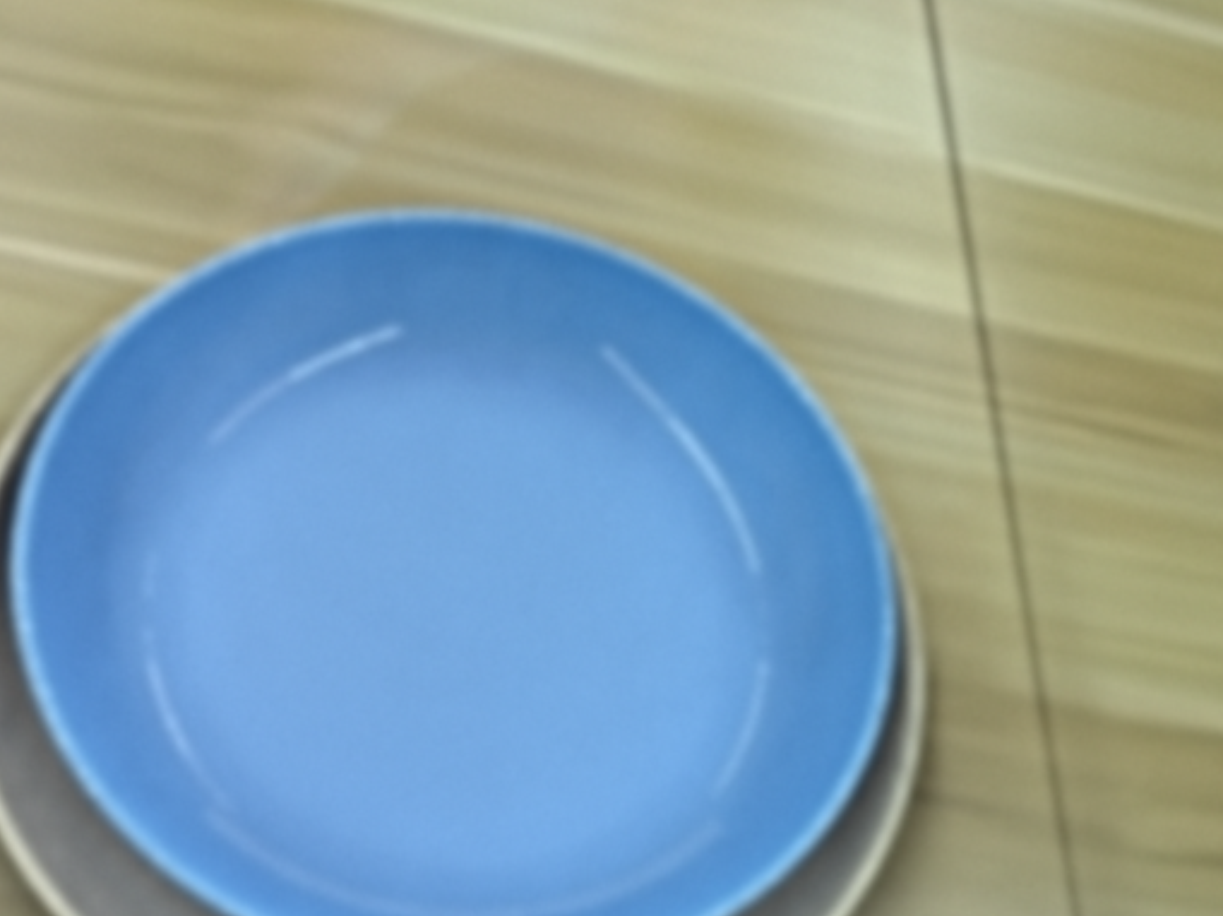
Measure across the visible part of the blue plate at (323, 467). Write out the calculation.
True size ≈ 19.3 cm
Edges: (14, 597), (893, 597)
Apparent size = 893 − 14 = 879 px
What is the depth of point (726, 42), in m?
0.49
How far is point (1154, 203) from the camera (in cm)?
50.4
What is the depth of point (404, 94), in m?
0.43
